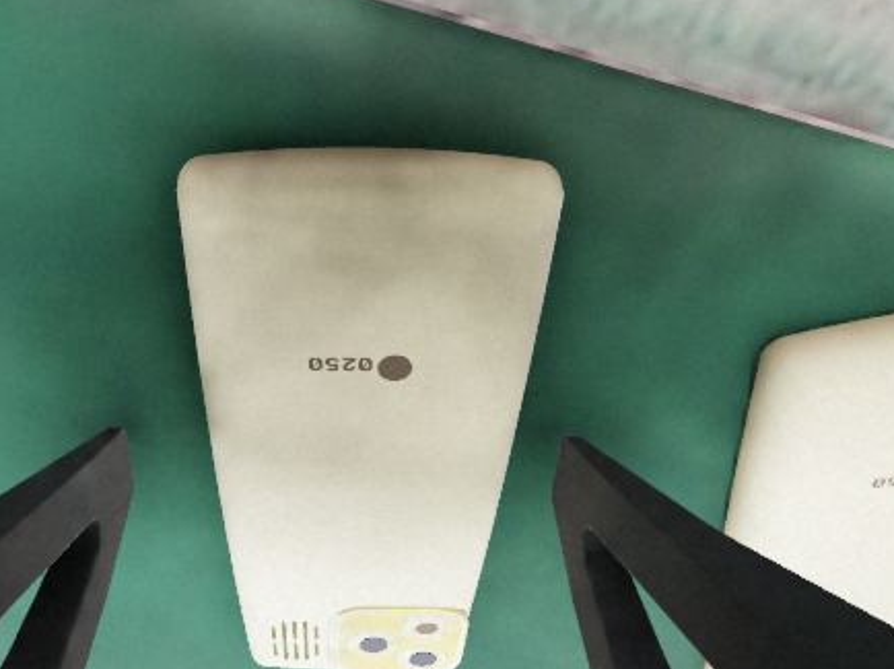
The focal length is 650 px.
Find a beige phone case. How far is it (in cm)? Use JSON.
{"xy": [410, 291], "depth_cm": 9.2}
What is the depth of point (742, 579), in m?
0.07
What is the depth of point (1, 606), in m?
0.07
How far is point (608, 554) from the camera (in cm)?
9.9
